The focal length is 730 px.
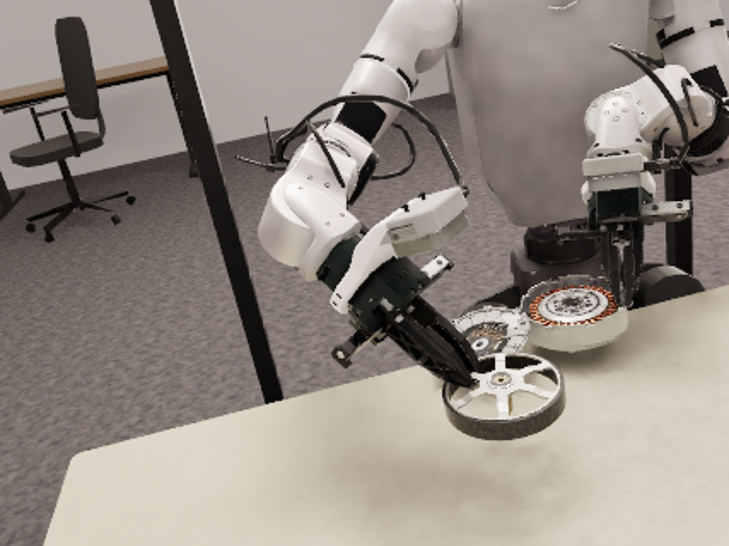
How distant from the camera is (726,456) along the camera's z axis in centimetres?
50.4

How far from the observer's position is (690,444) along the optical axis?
0.522m

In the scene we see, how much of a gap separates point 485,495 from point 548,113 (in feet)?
1.461

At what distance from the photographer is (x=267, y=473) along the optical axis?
0.583m

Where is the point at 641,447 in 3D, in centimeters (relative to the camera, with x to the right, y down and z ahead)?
(20.0, 12.6, 52.8)

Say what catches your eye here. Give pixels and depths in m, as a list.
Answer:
- silver spoked rotor (492, 381): 0.512 m

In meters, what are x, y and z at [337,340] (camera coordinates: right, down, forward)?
(-0.091, 0.225, 2.447)

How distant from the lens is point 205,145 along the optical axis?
134.0 centimetres

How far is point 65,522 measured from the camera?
1.884 feet

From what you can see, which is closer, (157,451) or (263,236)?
(263,236)

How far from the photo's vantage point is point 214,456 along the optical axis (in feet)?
2.025

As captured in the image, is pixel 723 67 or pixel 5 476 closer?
pixel 723 67

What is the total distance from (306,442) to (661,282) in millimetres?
539

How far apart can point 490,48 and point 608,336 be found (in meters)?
0.328

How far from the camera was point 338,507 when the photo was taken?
531 mm

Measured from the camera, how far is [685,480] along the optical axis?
19.33 inches

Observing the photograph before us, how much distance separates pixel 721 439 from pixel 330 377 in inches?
69.50

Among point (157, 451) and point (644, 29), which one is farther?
point (644, 29)
